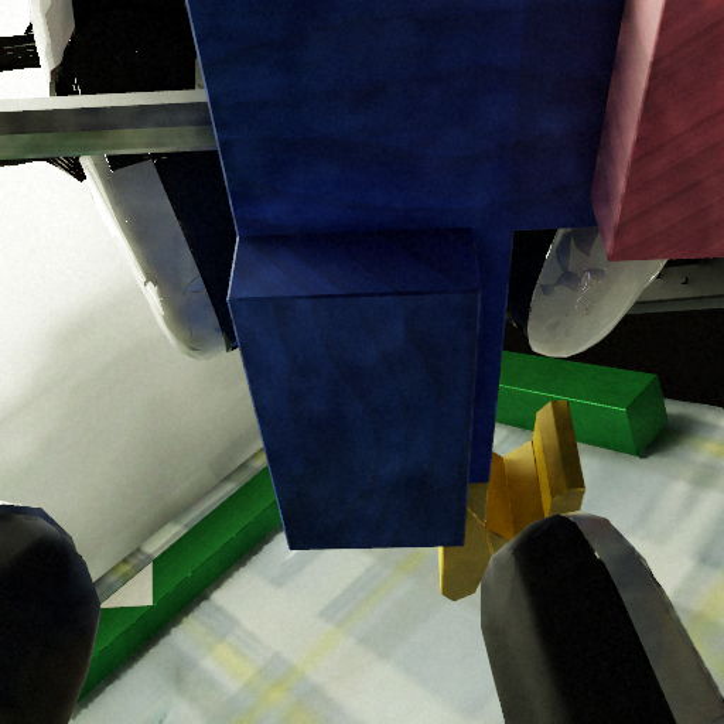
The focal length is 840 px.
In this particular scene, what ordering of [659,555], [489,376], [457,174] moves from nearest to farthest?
[457,174]
[489,376]
[659,555]

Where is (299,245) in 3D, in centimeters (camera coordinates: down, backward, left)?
(-1.3, -9.1, 0.7)

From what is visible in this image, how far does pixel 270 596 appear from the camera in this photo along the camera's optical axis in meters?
0.347

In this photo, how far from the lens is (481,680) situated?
0.274 meters

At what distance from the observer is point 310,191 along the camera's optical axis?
0.288 ft

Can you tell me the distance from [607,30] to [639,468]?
283mm

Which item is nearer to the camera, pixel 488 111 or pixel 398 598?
pixel 488 111

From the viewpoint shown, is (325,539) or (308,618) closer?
(325,539)

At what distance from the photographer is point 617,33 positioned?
0.075m

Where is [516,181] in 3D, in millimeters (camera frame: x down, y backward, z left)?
(-19, -87, -16)

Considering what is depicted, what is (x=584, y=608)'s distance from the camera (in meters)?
0.088

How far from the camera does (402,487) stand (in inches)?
4.39

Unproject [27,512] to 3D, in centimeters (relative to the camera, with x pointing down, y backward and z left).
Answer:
(1.7, -9.8, 3.9)

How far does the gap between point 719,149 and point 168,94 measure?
55 mm

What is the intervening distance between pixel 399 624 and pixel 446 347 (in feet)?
0.782

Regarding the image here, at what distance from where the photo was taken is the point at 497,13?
0.241 feet

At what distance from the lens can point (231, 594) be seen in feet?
1.172

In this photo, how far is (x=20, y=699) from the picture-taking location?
84 mm

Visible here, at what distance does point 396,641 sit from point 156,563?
127mm

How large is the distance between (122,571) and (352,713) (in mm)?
161

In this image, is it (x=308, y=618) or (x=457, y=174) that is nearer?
(x=457, y=174)

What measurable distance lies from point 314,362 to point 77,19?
0.219 ft

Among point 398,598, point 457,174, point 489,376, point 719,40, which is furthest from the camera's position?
point 398,598
